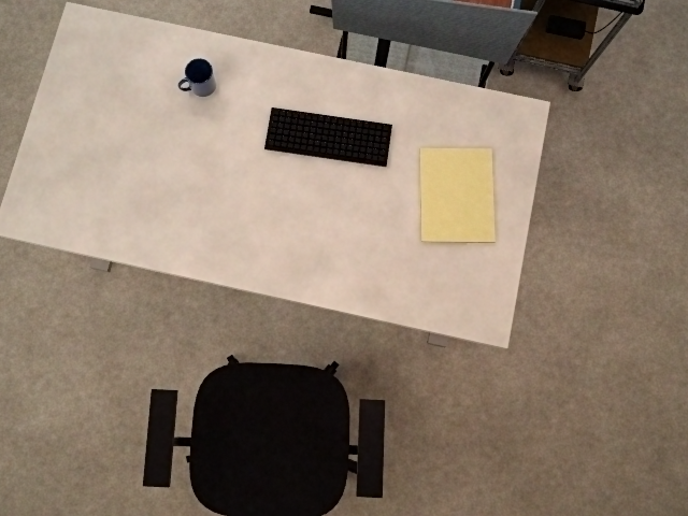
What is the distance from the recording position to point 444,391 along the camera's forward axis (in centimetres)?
277.4

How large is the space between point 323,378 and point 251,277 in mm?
417

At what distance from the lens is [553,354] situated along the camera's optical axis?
2816 mm

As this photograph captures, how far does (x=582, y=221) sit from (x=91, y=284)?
1896mm

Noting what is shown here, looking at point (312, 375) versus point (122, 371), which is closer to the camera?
point (312, 375)

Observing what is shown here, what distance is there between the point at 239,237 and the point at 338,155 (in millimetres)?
372

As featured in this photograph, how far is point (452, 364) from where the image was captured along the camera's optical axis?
9.169 feet

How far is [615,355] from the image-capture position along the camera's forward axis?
2824mm

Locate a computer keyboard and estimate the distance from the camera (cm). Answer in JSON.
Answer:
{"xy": [285, 131], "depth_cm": 217.7}

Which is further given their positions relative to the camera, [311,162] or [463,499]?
[463,499]

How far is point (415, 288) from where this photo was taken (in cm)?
211.6

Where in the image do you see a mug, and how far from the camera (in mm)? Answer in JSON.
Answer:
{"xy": [197, 76], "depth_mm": 2216}

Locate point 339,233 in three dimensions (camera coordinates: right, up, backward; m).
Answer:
(-0.014, 0.069, -2.140)

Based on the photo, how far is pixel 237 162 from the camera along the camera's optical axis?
7.129ft

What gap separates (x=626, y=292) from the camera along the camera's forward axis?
9.427 ft

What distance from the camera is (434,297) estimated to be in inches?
83.18

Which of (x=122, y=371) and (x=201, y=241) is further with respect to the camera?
(x=122, y=371)

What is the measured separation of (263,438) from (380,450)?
0.397 metres

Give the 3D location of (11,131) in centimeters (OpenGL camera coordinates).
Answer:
(-132.0, 50.2, -291.9)
